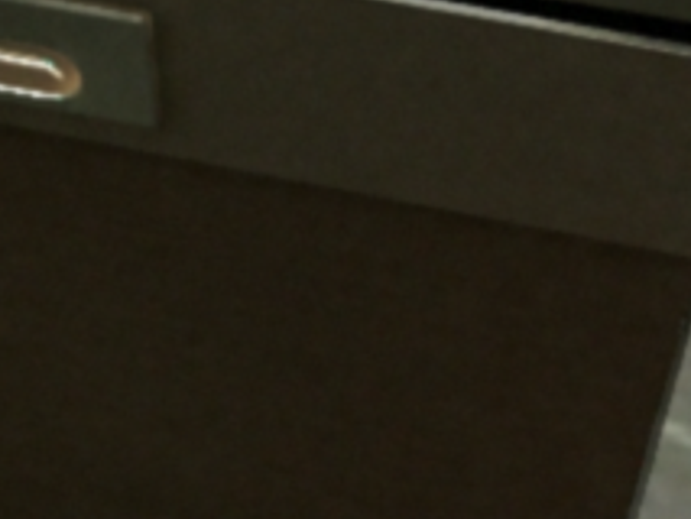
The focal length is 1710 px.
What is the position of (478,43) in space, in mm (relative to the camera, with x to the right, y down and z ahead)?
(40, -65, 517)

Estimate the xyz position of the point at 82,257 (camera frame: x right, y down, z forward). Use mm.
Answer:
(-102, -1, 669)

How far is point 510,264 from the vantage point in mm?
608

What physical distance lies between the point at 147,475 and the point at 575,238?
288mm

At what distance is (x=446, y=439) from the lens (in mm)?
709

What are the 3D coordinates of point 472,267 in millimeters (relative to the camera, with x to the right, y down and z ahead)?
(46, 3, 615)

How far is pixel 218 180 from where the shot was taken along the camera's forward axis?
2.004 ft

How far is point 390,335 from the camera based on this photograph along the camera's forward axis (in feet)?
2.165

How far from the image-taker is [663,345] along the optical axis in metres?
0.623

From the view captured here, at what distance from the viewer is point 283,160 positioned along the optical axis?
0.578 meters

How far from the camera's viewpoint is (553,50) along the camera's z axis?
512mm

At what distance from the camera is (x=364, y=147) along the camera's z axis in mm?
563

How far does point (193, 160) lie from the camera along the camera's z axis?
0.589 meters
